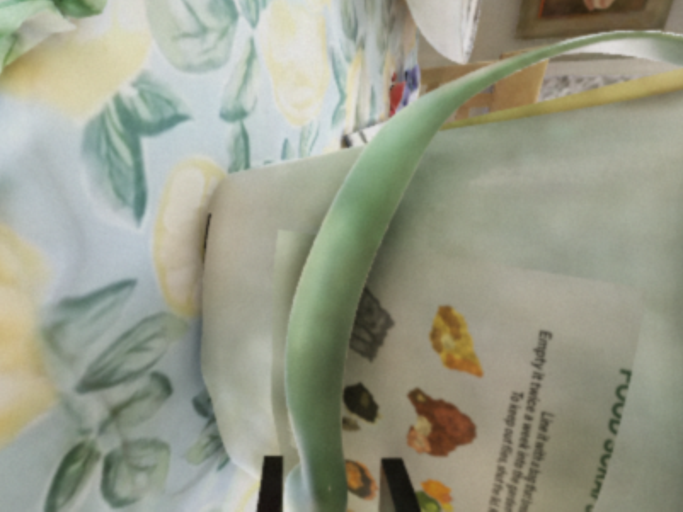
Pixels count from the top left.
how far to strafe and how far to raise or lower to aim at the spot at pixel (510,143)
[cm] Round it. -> 6 cm to the right, 12 cm up.
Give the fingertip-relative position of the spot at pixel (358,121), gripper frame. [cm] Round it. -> 5 cm to the right, 16 cm up, 26 cm forward.
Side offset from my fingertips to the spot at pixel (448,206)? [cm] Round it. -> 4 cm to the right.
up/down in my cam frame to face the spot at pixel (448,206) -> Up.
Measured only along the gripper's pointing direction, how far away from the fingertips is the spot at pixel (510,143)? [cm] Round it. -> 1 cm.
